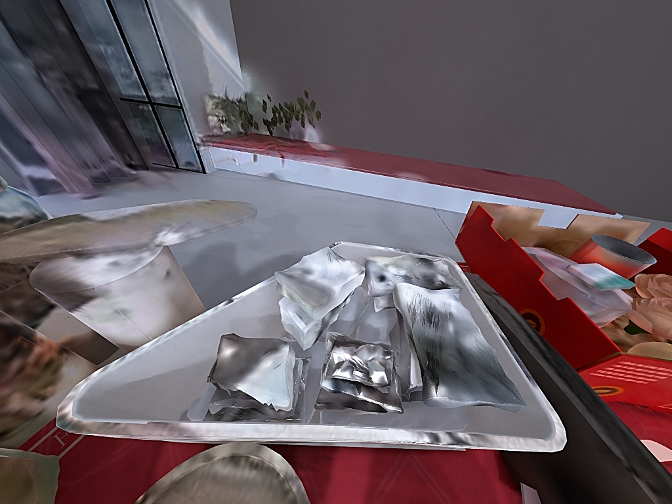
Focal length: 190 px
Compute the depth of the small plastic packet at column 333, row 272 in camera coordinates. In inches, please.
5.8

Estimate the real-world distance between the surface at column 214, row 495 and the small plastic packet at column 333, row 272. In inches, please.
5.1

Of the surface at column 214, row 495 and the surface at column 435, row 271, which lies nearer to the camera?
surface at column 214, row 495

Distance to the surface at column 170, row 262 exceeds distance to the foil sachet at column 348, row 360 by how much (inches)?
3.8

